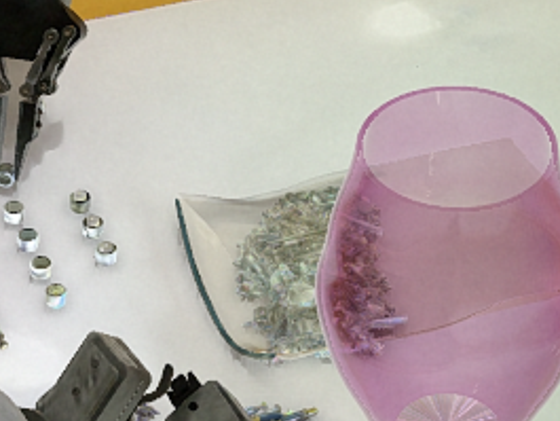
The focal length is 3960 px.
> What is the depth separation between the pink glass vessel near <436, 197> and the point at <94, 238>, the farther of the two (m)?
0.39 meters farther.
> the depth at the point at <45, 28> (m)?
Estimated at 2.87 meters.
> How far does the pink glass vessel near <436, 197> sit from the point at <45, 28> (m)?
Around 0.49 meters, point to point.
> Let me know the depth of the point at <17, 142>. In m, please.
It's 2.89 meters away.
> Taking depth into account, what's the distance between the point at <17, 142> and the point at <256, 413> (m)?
Approximately 0.31 meters.
